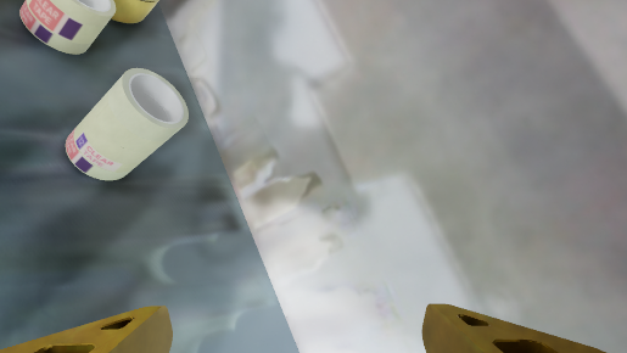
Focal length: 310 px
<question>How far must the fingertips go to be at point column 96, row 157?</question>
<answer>around 195mm</answer>
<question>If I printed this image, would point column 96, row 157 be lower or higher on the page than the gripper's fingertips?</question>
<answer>higher</answer>
